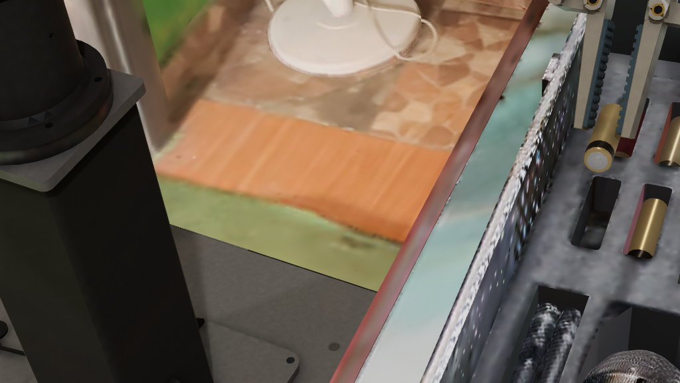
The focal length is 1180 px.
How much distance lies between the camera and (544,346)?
1.851ft

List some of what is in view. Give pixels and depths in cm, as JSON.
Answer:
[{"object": "black antenna", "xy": [531, 346], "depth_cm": 56.2}]

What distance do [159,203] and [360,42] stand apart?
3.681 ft

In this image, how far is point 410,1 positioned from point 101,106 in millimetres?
1350

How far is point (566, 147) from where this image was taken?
655 millimetres

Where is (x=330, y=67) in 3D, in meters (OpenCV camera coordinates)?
(-0.017, -0.220, 2.094)

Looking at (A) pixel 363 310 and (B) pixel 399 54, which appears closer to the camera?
(A) pixel 363 310

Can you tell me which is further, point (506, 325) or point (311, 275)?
point (311, 275)

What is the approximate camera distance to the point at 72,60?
905mm

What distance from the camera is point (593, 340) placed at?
0.56m

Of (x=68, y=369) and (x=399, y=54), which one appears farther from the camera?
(x=399, y=54)

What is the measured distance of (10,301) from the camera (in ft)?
3.48

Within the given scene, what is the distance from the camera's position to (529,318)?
0.58 metres

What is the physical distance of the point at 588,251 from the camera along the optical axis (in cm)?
59.7

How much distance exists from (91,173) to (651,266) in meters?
0.51

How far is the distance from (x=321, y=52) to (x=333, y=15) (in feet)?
0.32

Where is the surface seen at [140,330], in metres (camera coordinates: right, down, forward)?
(-0.182, 0.127, 1.073)

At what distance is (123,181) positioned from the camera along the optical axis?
0.99 meters
